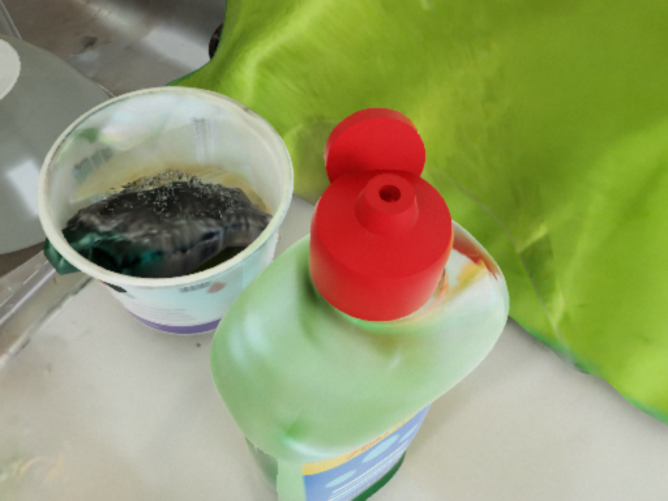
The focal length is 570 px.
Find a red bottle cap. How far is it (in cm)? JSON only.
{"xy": [354, 239], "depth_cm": 10.4}
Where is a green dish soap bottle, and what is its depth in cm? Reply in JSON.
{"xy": [320, 369], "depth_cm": 12.0}
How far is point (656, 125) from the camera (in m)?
0.262
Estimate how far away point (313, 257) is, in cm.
11.2
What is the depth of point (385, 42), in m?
0.312
